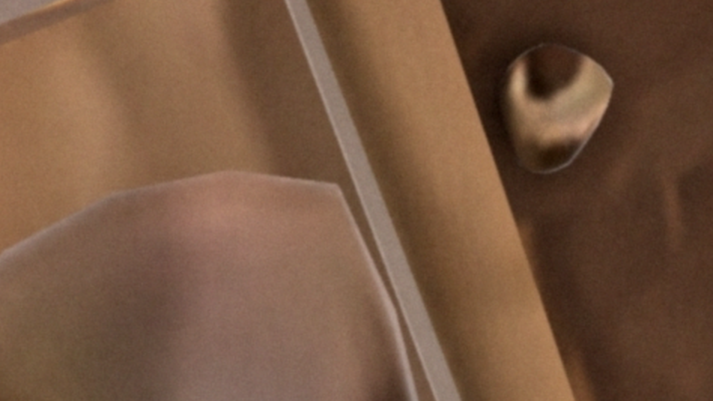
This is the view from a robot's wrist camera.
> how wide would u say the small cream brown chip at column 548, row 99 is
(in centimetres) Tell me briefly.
About 2.5 cm.
